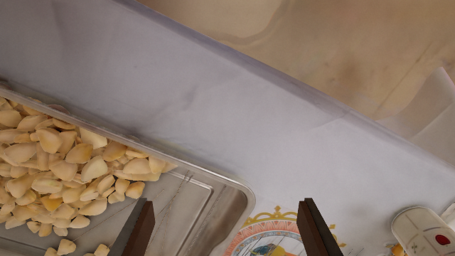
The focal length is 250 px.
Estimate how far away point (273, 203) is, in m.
0.465
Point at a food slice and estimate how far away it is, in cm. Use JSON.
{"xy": [76, 156], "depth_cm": 35.0}
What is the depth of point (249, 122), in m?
0.395
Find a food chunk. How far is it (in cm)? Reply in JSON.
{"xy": [20, 151], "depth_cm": 34.1}
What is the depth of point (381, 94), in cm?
120.3
